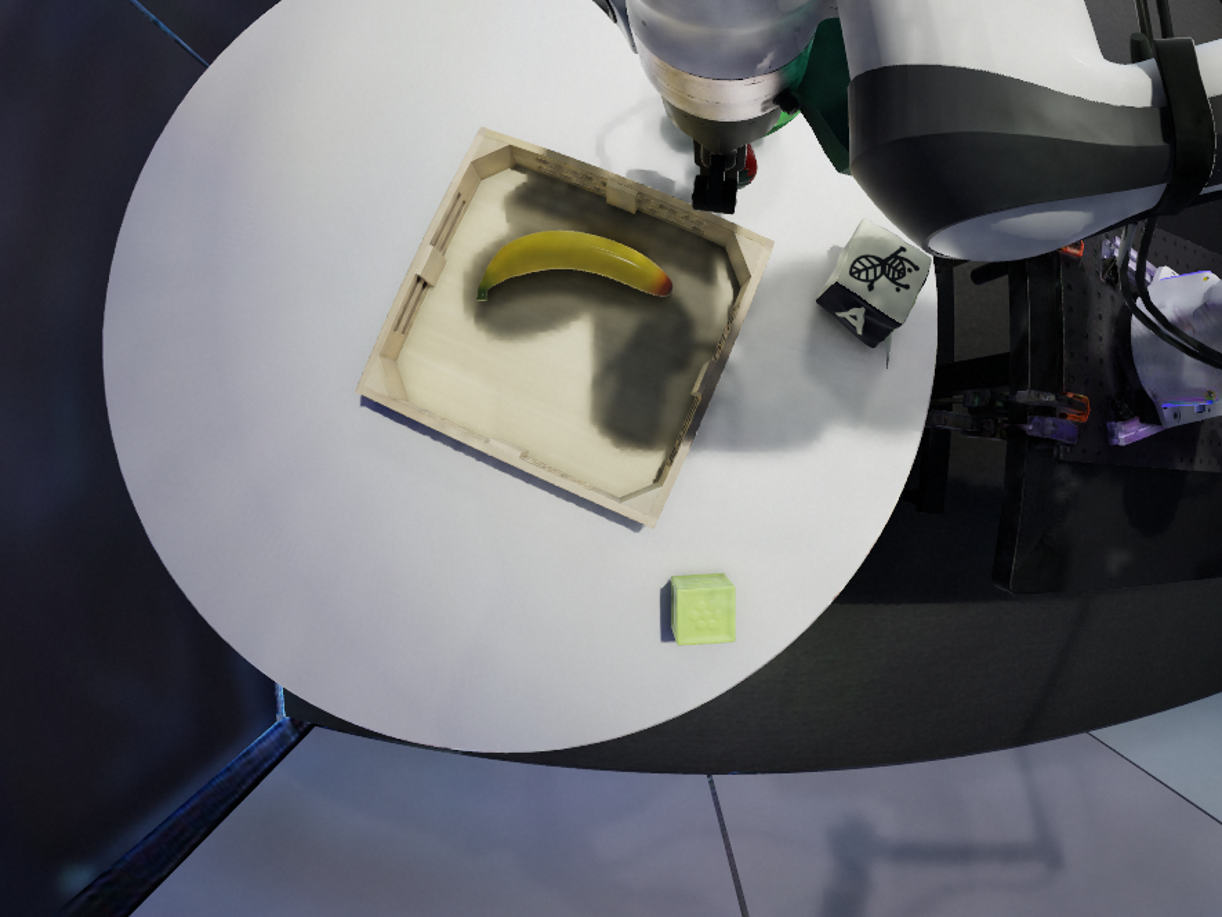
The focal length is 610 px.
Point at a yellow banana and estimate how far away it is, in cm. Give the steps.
Position in the image: (561, 252)
Opposite edges: (487, 266), (654, 262)
Apparent size = sqrt((654 - 487)^2 + (266 - 262)^2) = 167 px
Real size: about 15.5 cm
Depth = focal length * real size / apparent size = 610 * 15.5 / 167 = 56.6 cm
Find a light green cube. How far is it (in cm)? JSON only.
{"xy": [706, 602], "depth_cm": 51.8}
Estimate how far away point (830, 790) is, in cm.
117.9
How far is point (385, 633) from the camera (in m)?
0.587
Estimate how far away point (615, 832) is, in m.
1.051
